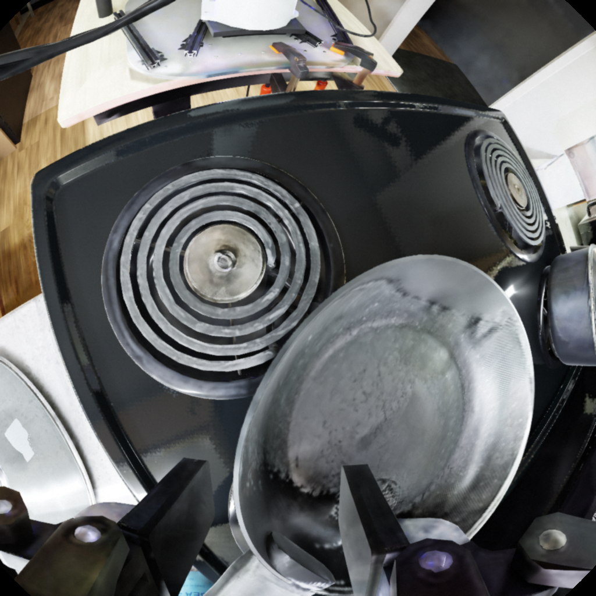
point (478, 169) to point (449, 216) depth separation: 8.0 centimeters
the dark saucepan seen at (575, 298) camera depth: 24.4 centimeters
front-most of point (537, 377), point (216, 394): point (216, 394)
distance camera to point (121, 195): 17.5 centimeters
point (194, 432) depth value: 17.4 centimeters
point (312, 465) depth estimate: 17.7 centimeters
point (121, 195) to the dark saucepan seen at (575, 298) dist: 53.5 centimeters
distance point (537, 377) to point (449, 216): 29.4 centimeters
